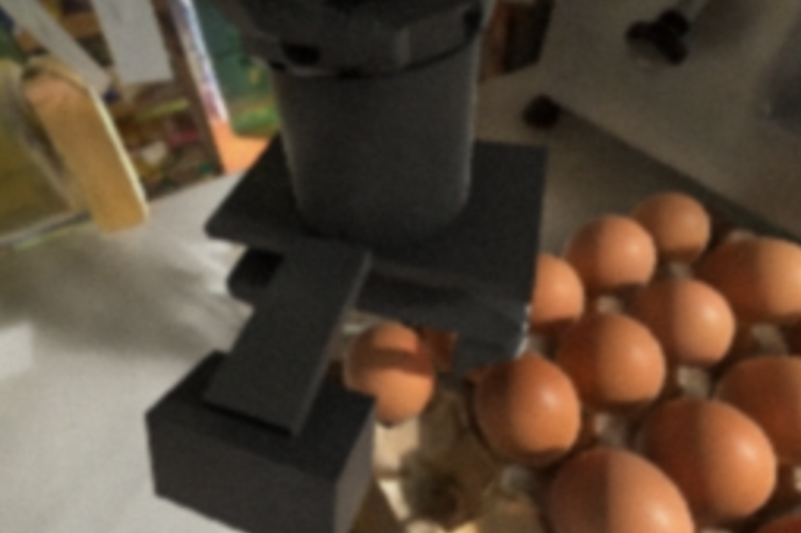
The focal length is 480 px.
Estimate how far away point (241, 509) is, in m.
0.095
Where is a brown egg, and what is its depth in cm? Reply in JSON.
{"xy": [395, 367], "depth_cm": 21.5}
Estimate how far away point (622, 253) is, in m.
0.250
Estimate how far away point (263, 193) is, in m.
0.167
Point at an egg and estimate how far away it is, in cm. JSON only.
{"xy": [783, 272], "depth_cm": 22.0}
